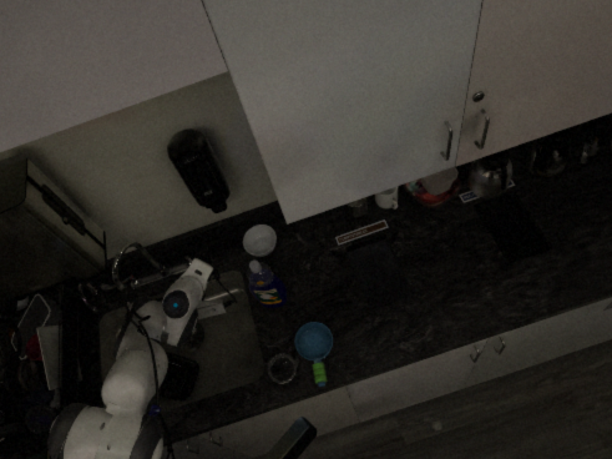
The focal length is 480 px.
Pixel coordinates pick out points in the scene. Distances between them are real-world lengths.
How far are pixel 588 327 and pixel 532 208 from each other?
515mm

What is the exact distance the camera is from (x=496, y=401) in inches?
84.10

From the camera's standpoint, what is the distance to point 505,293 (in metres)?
1.47

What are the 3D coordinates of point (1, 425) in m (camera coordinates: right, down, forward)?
(-0.870, 0.561, 1.341)

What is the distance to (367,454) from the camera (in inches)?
82.90

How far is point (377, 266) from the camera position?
6.858ft

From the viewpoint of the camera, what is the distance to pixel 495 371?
194.9cm

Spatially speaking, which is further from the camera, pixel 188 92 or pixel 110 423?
pixel 188 92

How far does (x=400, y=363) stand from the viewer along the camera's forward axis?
1417 millimetres

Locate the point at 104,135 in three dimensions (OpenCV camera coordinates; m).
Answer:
(-0.517, -0.241, 1.192)

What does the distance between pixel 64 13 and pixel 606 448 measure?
2343 millimetres

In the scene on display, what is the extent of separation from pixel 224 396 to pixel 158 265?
0.48 meters

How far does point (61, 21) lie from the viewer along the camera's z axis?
1.991 feet

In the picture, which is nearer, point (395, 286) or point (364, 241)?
point (364, 241)

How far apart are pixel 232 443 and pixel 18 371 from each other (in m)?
0.76

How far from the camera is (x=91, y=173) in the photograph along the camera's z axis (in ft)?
4.22

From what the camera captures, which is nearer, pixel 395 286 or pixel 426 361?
pixel 426 361
